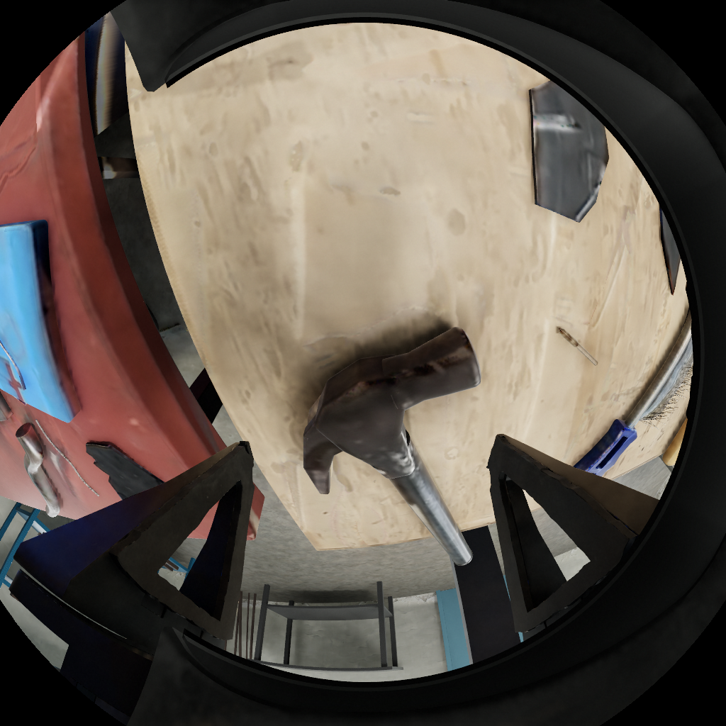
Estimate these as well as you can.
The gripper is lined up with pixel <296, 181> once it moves 1.2 inches left and 3.6 inches up.
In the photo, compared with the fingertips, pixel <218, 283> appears higher.
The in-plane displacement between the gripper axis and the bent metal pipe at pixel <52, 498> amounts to 15.6 inches left and 6.8 inches down.
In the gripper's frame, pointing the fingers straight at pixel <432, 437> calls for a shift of 1.6 inches right and 2.0 inches down.
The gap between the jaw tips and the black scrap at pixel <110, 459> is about 8.4 inches.
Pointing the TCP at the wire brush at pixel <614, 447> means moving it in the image down.
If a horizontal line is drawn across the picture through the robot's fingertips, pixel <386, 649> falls below it.
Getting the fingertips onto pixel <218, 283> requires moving 2.8 inches left, 1.9 inches up and 2.3 inches forward.
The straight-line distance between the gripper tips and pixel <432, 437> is 3.6 inches.
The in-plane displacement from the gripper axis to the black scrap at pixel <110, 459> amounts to 7.8 inches left and 2.7 inches down.
